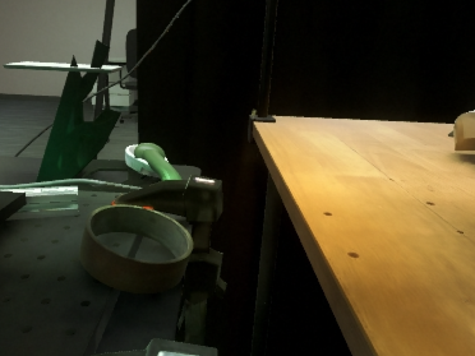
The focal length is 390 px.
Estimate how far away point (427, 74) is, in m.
0.944
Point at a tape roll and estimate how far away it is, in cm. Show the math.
Position in the image: (146, 272)
Edge pixels: (81, 236), (187, 262)
Apparent size = √((187 − 81)² + (262 − 236)²) = 109 px
Actual size ≈ 7.7 cm
Distance from the camera = focal length × actual size ÷ apparent size = 390 × 7.7 ÷ 109 = 27.6 cm
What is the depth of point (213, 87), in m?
0.931
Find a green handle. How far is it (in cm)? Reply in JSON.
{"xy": [135, 156], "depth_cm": 50.3}
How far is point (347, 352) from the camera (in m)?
1.225
